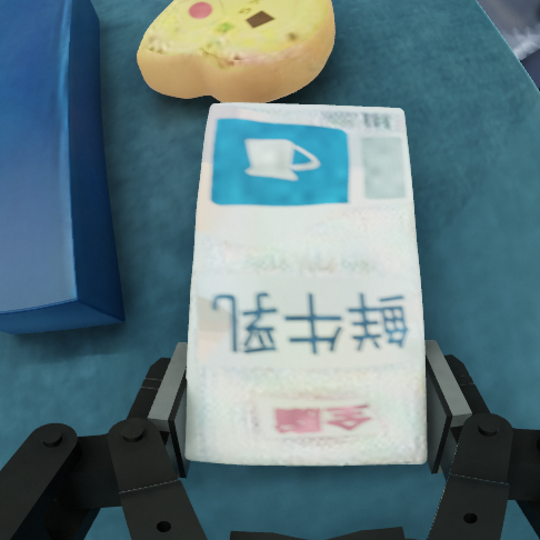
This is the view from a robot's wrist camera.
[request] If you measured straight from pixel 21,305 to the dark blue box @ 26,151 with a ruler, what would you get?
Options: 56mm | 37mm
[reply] 56mm
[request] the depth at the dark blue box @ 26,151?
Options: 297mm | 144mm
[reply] 144mm
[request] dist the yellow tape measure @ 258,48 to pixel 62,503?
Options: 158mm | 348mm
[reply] 158mm
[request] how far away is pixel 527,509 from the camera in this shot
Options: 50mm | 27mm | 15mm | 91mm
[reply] 91mm
